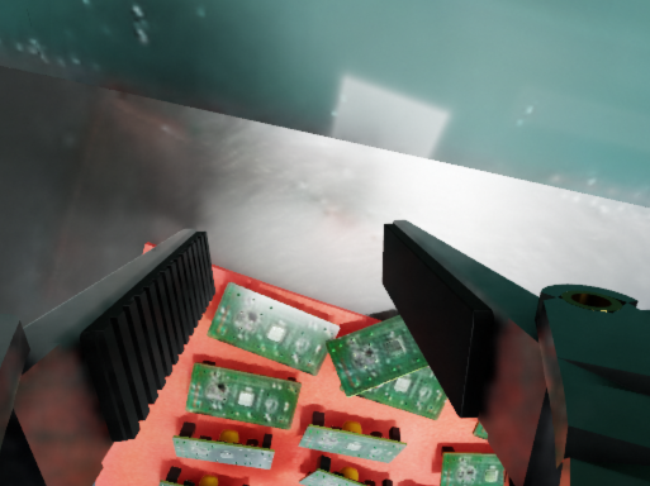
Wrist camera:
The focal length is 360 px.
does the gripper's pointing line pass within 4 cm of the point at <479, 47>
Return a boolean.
False
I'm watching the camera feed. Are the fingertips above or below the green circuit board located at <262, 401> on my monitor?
Above
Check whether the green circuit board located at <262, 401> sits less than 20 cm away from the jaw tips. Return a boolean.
True
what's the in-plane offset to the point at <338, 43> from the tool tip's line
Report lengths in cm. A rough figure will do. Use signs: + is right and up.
(+2, +7)
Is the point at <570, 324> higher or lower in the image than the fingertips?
Lower
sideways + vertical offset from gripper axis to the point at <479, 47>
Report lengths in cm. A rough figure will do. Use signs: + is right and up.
(+7, +7)
